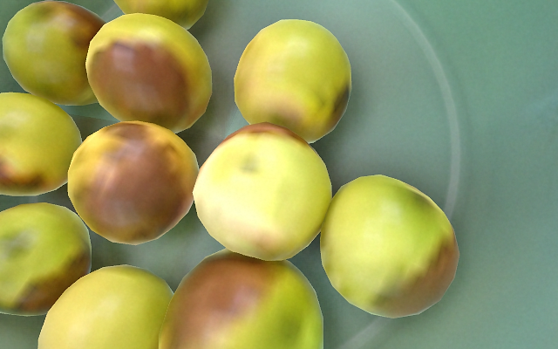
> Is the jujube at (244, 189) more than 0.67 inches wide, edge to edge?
Yes
